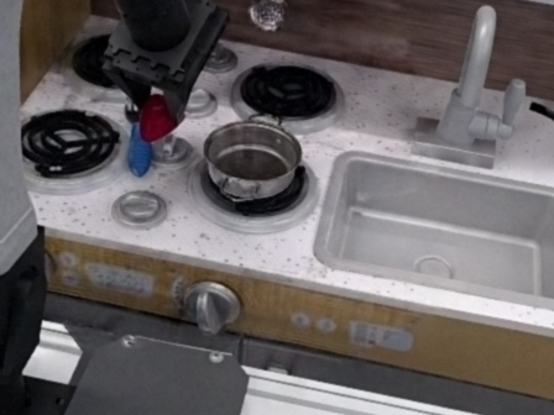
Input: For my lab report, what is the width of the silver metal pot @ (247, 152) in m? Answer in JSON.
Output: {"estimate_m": 0.098}
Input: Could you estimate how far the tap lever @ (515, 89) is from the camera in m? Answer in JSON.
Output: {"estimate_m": 1.000}
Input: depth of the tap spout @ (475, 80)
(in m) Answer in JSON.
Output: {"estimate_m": 0.911}
